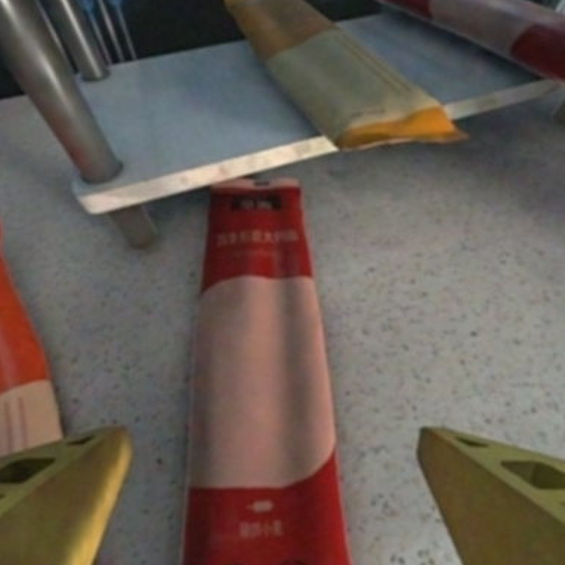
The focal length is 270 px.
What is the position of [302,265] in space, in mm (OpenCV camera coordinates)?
(10, -12, 193)

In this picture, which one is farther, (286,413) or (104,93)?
(104,93)

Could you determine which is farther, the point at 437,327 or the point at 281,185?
the point at 281,185

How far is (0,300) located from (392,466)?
25.3cm

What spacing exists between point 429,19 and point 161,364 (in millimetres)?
393

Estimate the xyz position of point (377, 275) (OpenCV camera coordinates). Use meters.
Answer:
(0.066, -0.006, 0.213)

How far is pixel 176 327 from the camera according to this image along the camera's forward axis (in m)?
0.18

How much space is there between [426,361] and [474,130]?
0.28m

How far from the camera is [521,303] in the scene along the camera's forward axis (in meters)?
0.20

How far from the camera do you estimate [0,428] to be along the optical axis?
12.3 cm

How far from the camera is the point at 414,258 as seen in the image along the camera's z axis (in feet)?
0.73

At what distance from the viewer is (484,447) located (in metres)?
0.07

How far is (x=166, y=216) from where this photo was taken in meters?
0.24

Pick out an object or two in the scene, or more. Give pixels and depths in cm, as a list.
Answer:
- yellow pasta bag (333, 85): 19.3 cm

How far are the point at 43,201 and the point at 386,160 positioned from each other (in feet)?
1.13

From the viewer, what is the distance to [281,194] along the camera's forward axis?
0.24 metres

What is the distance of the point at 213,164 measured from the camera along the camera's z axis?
17.5cm

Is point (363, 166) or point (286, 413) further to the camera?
point (363, 166)
